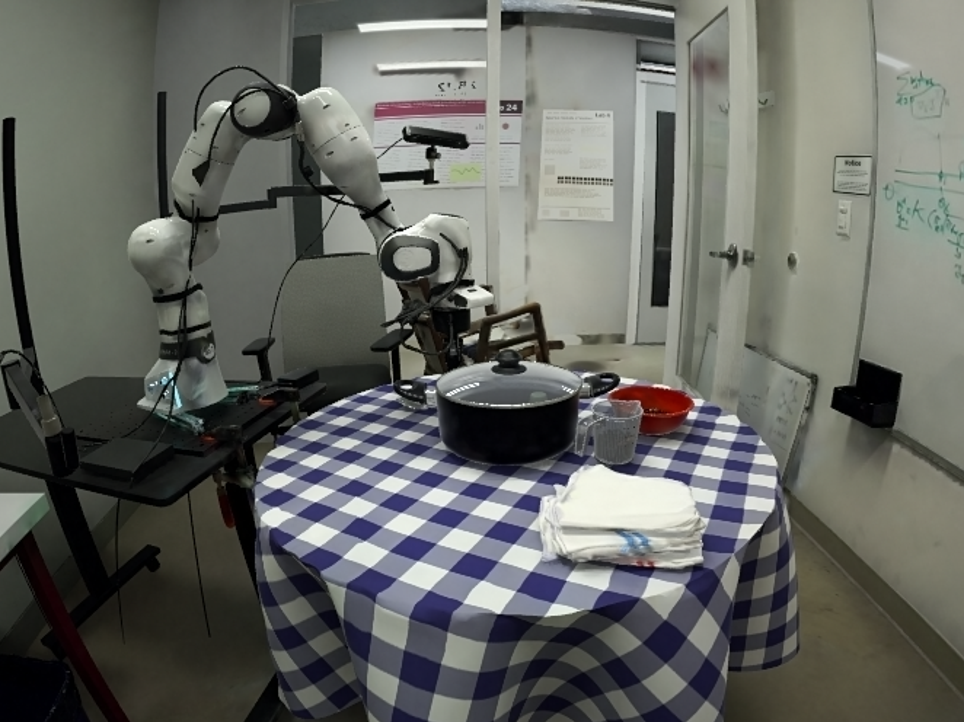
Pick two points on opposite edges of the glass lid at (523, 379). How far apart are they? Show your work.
Physical span ≈ 24.4 cm
Edges: (438, 379), (580, 379)
Apparent span = 580 - 438 = 142 px
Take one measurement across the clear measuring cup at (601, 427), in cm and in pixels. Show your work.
Physical span ≈ 10.1 cm
Edges: (576, 422), (637, 435)
Apparent span = sqrt((637 - 576)^2 + (435 - 422)^2) = 62 px
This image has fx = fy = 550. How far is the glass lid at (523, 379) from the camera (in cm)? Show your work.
Distance from the camera = focal length * physical span / apparent span = 550 * 24.4 / 142 = 94.5 cm
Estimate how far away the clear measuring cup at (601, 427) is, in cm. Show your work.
Distance from the camera = focal length * physical span / apparent span = 550 * 10.1 / 62 = 89.6 cm
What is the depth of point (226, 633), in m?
1.400
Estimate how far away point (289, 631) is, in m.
0.725
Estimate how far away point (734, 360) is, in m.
1.965
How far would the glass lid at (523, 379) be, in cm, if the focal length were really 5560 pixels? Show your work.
Distance from the camera = focal length * physical span / apparent span = 5560 * 24.4 / 142 = 955.4 cm
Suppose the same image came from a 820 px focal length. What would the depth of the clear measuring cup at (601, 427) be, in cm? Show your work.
Distance from the camera = focal length * physical span / apparent span = 820 * 10.1 / 62 = 133.6 cm
